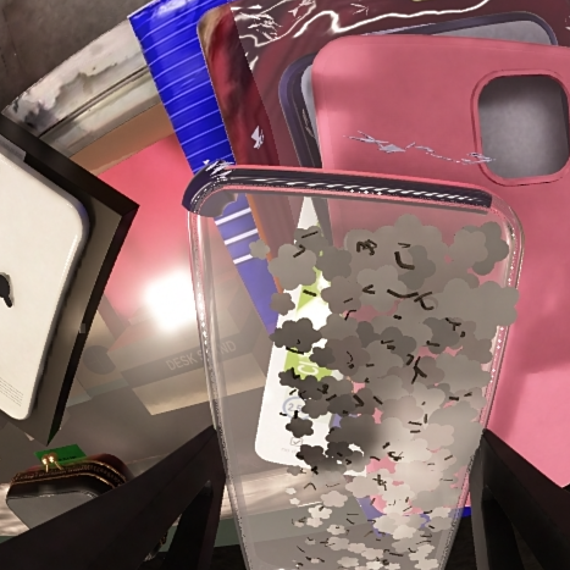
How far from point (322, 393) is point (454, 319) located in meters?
0.032

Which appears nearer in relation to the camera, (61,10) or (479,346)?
(479,346)

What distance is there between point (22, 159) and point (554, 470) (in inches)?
9.86

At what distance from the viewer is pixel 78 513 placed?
0.065m

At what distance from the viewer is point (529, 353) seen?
4.62 inches

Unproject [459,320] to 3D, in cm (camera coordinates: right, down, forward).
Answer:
(3.4, 0.7, 8.5)

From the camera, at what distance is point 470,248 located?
7.9 cm

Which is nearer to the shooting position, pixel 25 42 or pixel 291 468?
pixel 291 468

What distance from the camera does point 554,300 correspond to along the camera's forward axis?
0.362 feet

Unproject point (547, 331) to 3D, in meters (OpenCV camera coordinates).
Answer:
(0.074, 0.013, 0.114)

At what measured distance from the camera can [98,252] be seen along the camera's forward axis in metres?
0.190

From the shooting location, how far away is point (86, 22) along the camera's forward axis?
3.762 ft

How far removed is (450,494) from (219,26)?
0.153 metres

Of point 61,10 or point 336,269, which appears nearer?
point 336,269

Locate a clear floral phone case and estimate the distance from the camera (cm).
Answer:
(407, 332), 8.8 cm

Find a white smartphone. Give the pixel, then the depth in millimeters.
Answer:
(18, 212), 179 millimeters

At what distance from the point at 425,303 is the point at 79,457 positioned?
11.08 inches

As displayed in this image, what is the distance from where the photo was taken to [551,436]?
12.9 cm

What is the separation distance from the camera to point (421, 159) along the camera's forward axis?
101 mm
